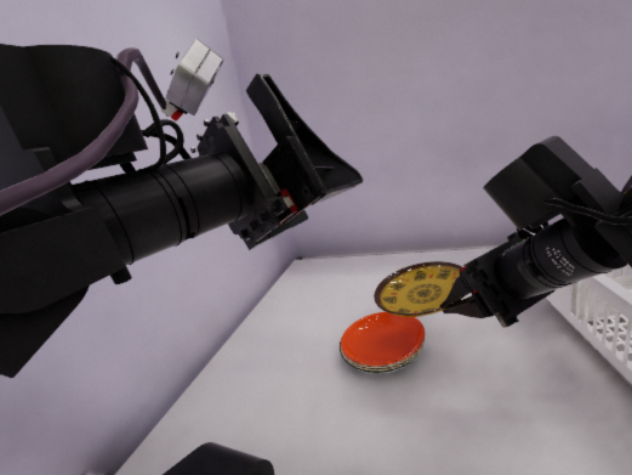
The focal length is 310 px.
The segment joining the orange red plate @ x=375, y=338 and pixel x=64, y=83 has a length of 529 millimeters.
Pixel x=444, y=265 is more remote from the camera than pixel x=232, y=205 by 257 millimeters.
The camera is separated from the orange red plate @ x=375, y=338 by 560 millimeters.
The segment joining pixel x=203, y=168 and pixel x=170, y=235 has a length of 55 millimeters.
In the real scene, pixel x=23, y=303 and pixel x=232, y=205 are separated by 133 millimeters, point to point.
